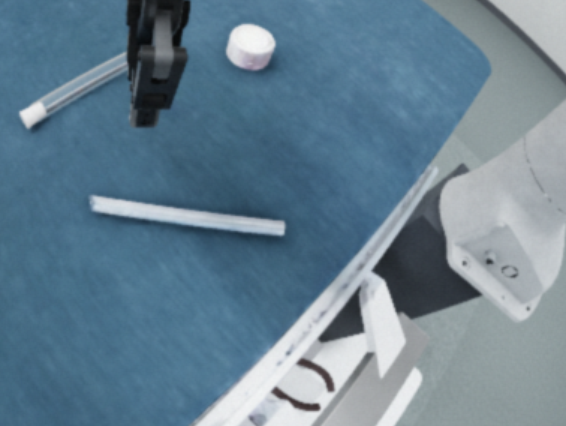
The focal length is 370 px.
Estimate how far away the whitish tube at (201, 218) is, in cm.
34.7
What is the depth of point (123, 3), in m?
0.47
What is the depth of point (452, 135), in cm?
171.5
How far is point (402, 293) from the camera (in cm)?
53.1
